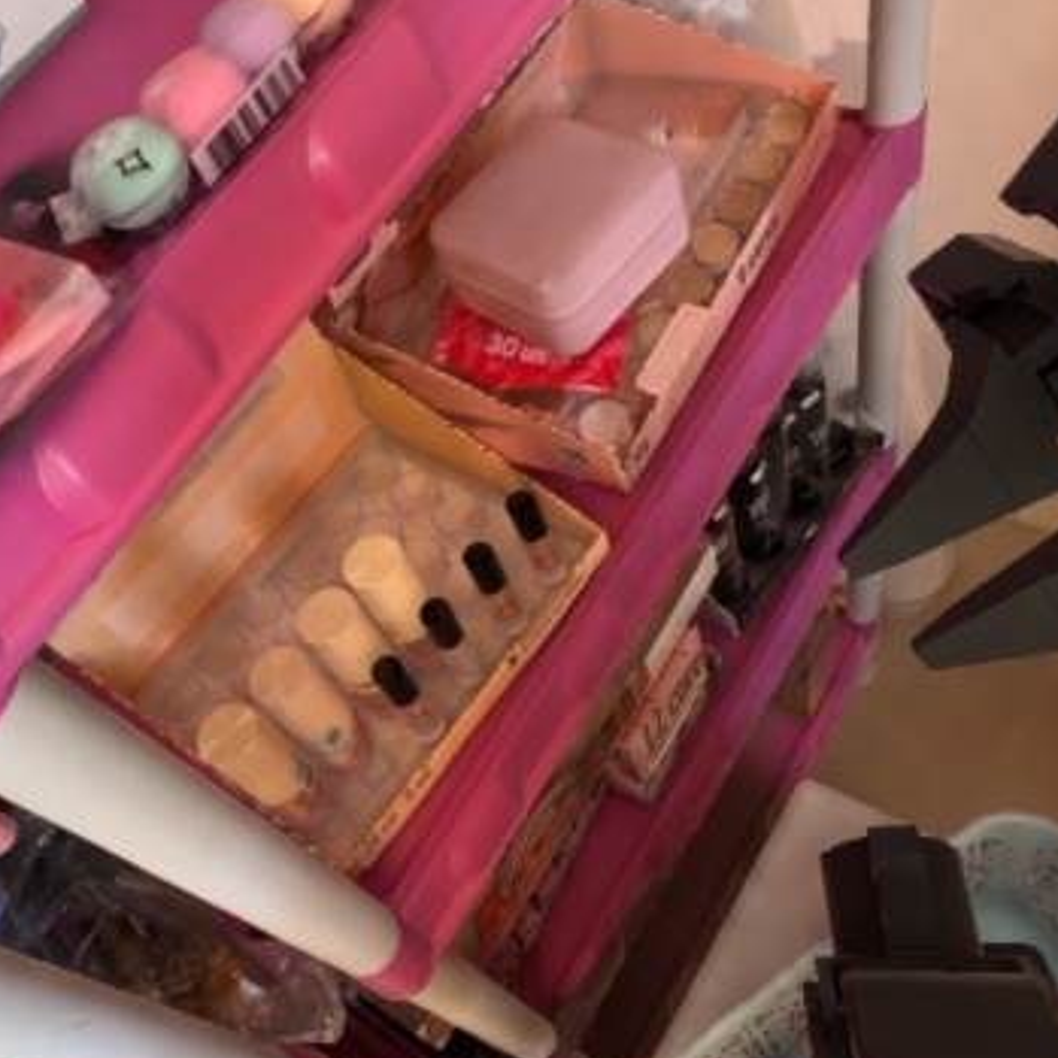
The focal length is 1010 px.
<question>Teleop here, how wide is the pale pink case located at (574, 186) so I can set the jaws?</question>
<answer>0.115 m</answer>
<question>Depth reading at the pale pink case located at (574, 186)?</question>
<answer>0.506 m</answer>
